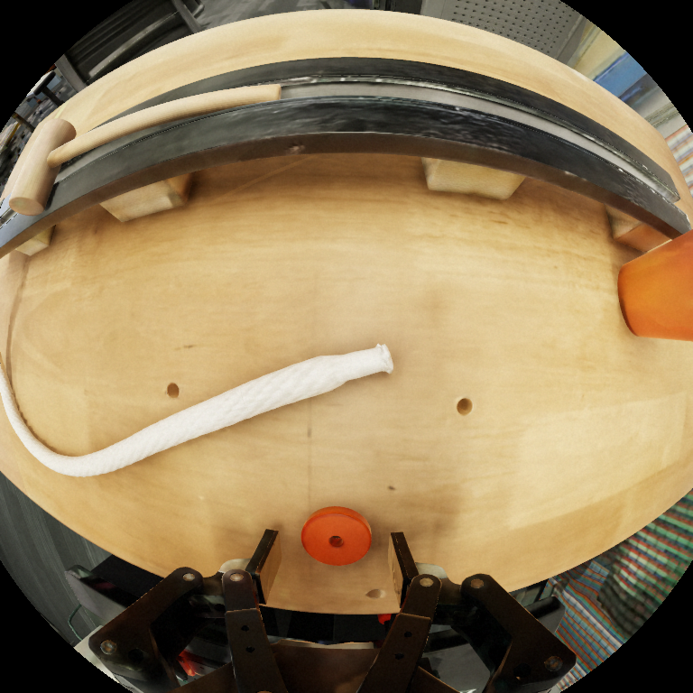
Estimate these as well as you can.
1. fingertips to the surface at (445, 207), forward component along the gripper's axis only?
0.9 cm
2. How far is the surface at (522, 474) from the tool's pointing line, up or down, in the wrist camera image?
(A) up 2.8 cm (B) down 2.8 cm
A
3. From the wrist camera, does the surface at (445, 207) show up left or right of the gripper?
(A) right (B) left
A
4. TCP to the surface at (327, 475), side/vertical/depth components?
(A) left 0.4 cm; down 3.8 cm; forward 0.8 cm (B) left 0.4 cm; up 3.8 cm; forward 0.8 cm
B
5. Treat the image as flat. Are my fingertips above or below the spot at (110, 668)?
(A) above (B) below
A
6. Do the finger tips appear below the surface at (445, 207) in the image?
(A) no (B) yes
B
